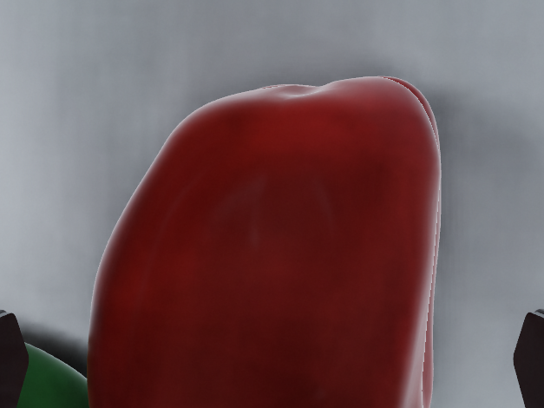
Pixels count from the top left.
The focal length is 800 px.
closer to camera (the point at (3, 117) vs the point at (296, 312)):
The point at (296, 312).
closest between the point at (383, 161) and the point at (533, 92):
The point at (383, 161).
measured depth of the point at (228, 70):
16 centimetres.
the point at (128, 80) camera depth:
16 centimetres.
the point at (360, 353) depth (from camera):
12 centimetres.
